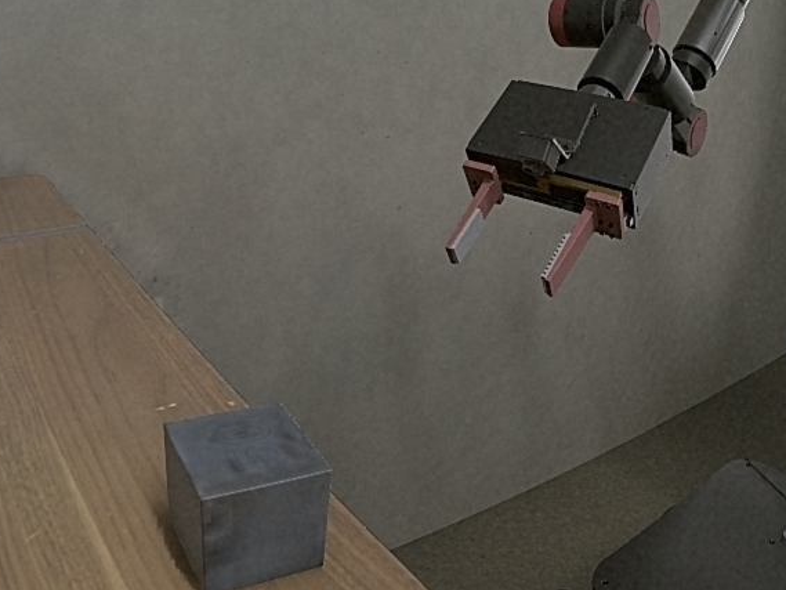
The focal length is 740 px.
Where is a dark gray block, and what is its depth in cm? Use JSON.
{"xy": [270, 495], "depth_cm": 26.2}
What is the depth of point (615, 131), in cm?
50.6
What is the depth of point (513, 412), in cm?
151.7
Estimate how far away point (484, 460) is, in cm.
152.8
